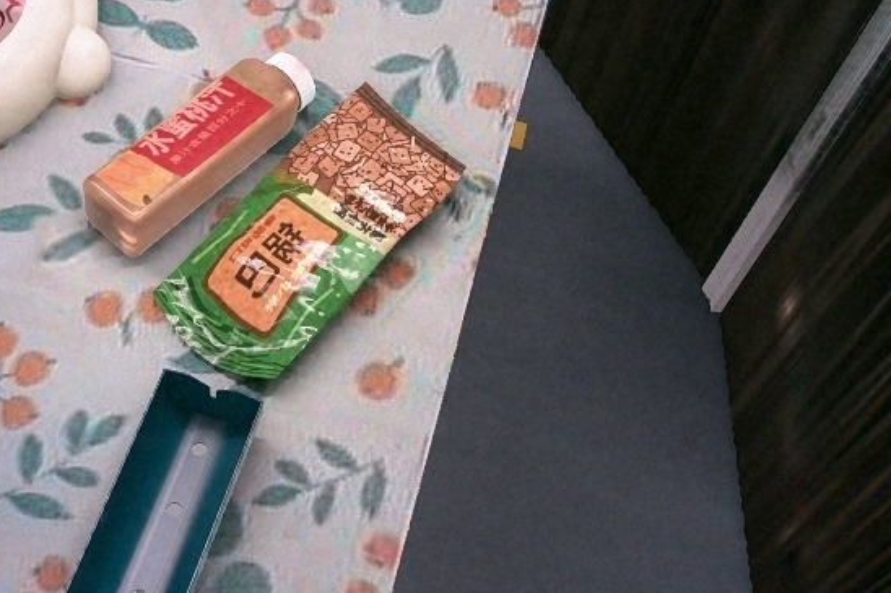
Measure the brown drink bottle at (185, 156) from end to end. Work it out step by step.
Real span ≈ 15.0 cm
Opposite edges: (97, 229), (285, 74)
Span in pixels = √((285 − 97)² + (229 − 74)²) = 244 px
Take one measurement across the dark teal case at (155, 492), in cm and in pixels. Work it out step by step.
Real span ≈ 5.9 cm
Opposite edges: (115, 476), (221, 518)
Span in pixels = √((221 − 115)² + (518 − 476)²) = 114 px
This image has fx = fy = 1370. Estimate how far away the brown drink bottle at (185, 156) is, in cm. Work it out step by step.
Distance = focal length × real span ÷ span in pixels = 1370 × 15.0 ÷ 244 = 84.2 cm
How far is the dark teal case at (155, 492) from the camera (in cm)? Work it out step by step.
Distance = focal length × real span ÷ span in pixels = 1370 × 5.9 ÷ 114 = 70.9 cm
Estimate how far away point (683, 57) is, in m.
1.591
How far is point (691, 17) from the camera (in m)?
1.553
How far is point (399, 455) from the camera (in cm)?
77.1
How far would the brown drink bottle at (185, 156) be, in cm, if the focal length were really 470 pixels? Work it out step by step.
Distance = focal length × real span ÷ span in pixels = 470 × 15.0 ÷ 244 = 28.9 cm
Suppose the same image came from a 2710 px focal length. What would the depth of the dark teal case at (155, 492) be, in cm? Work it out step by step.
Distance = focal length × real span ÷ span in pixels = 2710 × 5.9 ÷ 114 = 140.3 cm
